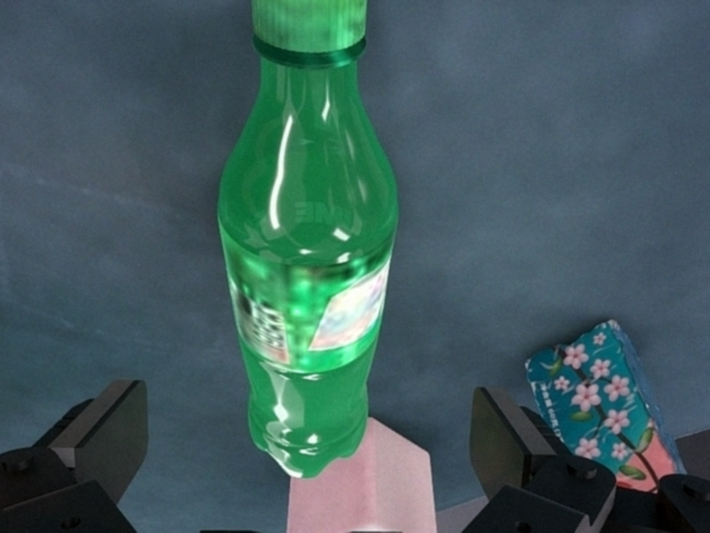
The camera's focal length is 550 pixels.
- Checking: how far is the point at (x=81, y=460) from my camera right now?
- 104 millimeters
- Checking: how far is the green plastic bottle at pixel (x=289, y=178) from my camera right now?
- 162 millimeters
- Checking: how far is the point at (x=397, y=523) from my camera right now?
- 332 millimeters
- Checking: how far is the point at (x=58, y=422) from my camera right now?
- 122 millimeters
